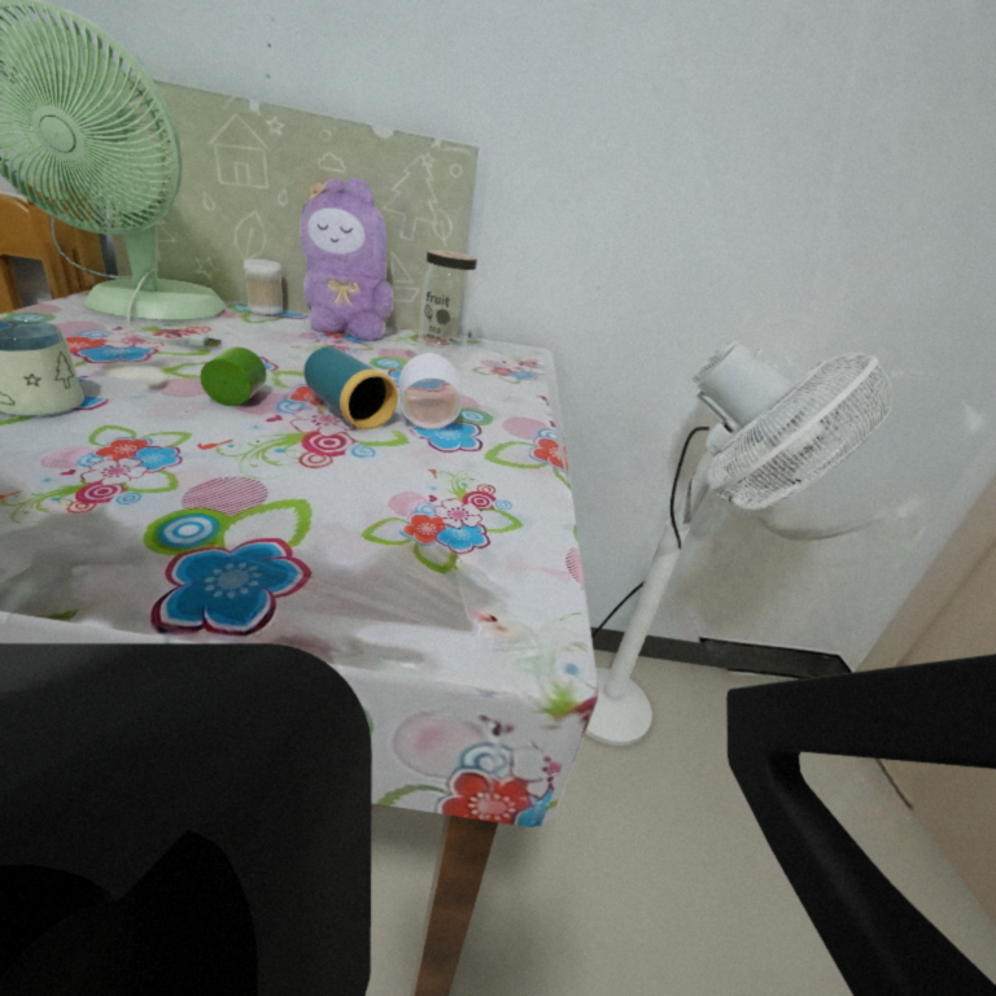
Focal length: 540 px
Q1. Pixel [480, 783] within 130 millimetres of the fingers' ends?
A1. No.

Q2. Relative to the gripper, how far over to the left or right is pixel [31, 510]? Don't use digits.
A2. Three hundred twenty-four millimetres left.

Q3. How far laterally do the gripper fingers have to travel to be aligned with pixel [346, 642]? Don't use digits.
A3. Eighty-five millimetres left.

